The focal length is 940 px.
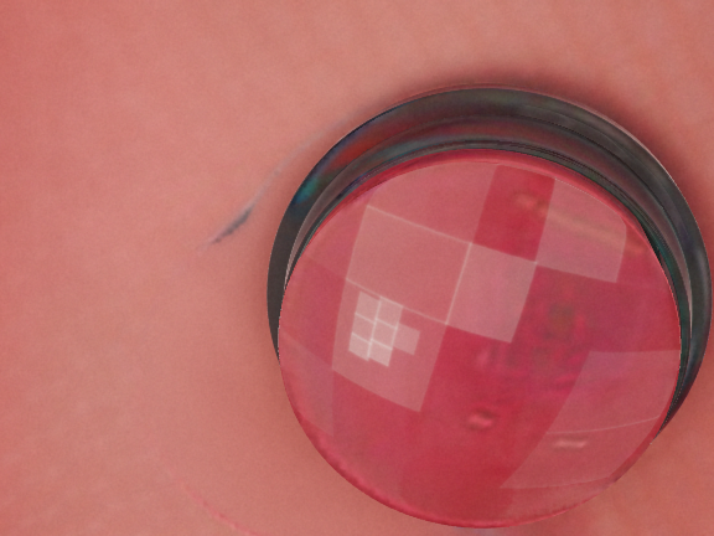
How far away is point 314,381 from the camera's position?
16.8 cm

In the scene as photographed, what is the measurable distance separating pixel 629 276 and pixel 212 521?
0.392 ft

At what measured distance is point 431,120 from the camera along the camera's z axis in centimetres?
17.2

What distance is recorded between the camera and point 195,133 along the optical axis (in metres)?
0.192

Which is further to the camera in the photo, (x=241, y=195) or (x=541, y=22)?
(x=241, y=195)

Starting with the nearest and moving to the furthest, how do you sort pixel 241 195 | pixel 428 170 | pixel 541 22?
pixel 428 170 → pixel 541 22 → pixel 241 195

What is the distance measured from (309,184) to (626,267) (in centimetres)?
6.3

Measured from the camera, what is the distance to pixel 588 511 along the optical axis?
20.6 centimetres

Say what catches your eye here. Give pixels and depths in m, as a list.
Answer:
- red button (522, 331): 0.155 m

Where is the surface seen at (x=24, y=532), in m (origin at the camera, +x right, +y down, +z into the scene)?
(-0.080, 0.064, 0.232)

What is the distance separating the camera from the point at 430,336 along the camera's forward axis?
15.8 cm

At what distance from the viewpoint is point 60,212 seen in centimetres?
20.2

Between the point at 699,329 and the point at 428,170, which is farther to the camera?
the point at 699,329

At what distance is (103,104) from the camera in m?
0.193

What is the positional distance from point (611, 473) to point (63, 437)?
12.5 centimetres

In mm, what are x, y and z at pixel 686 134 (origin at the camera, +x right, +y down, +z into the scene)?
(63, -25, 176)

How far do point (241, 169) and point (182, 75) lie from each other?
2.2cm

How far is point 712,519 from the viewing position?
0.202m
